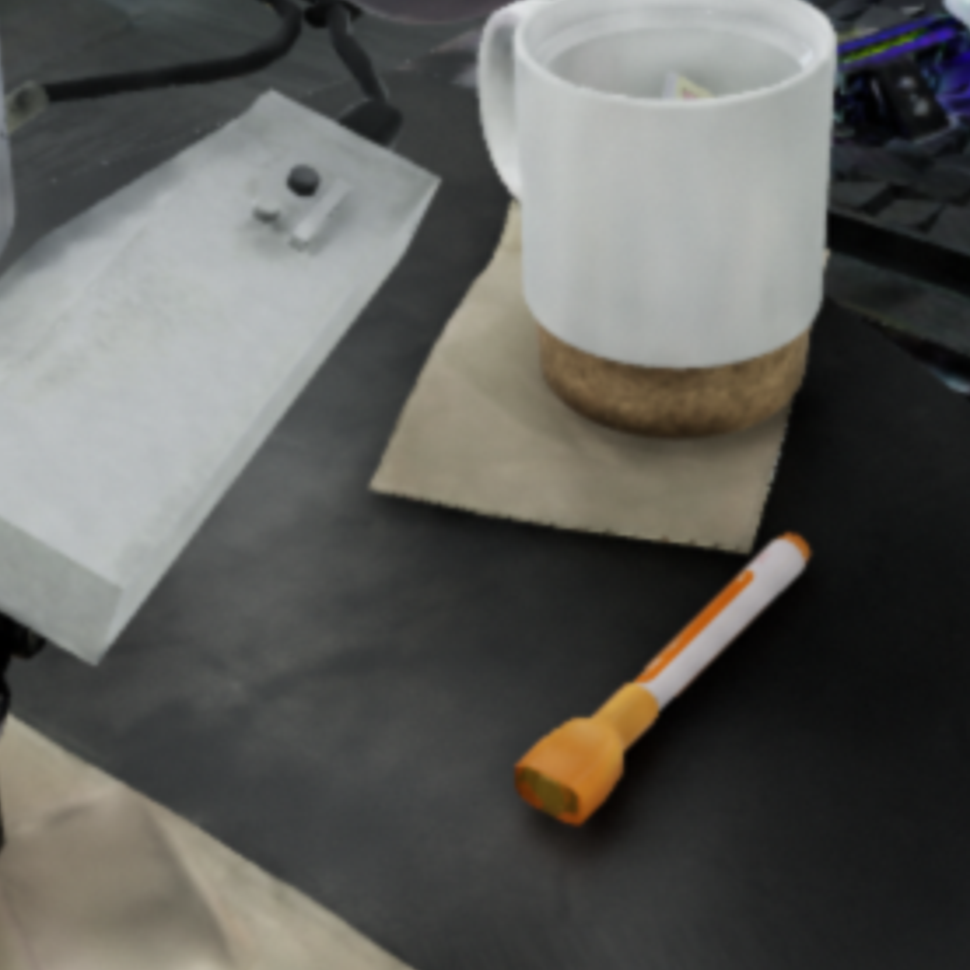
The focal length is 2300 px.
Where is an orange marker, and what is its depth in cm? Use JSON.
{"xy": [747, 597], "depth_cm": 59.2}
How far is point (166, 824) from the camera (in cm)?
54.4
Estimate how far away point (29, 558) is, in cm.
34.8
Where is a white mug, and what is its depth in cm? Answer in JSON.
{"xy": [698, 330], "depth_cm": 64.0}
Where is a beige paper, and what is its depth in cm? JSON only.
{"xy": [456, 432], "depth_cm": 67.2}
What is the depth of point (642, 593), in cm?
61.2
